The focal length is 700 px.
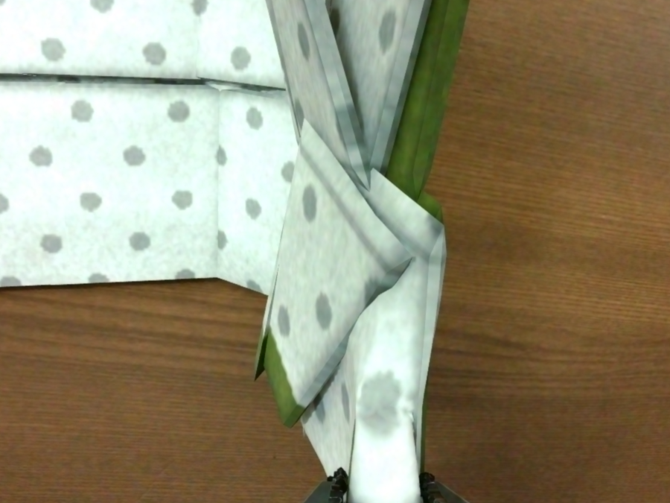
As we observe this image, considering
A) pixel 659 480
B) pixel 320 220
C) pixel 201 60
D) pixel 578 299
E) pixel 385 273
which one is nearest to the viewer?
pixel 385 273

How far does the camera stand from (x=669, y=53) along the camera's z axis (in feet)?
1.057

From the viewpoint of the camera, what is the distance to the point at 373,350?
5.27 inches

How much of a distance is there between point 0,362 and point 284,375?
0.184m

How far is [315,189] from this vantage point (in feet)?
0.525

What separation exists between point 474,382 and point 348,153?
0.833ft

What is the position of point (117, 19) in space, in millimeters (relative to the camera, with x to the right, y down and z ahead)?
(-79, -85, 258)

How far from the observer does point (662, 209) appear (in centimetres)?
35.5

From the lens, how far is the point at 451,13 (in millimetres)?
126

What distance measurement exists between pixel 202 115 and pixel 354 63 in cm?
13.4

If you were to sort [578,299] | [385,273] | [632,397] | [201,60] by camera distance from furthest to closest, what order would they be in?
[632,397]
[578,299]
[201,60]
[385,273]

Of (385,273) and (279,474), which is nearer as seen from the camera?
(385,273)

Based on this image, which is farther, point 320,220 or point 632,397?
point 632,397

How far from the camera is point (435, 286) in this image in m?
0.126

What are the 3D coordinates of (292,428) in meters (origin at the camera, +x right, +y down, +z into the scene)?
(-0.022, 0.090, 0.359)

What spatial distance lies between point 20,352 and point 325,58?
22.9 cm

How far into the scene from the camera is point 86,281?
29.7 centimetres

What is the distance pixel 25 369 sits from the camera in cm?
31.4

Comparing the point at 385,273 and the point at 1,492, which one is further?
the point at 1,492

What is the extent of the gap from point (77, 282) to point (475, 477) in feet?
0.799

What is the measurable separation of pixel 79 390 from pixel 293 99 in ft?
0.676

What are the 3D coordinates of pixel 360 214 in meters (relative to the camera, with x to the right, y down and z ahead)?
(0.005, -0.007, 0.141)

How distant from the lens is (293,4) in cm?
15.6
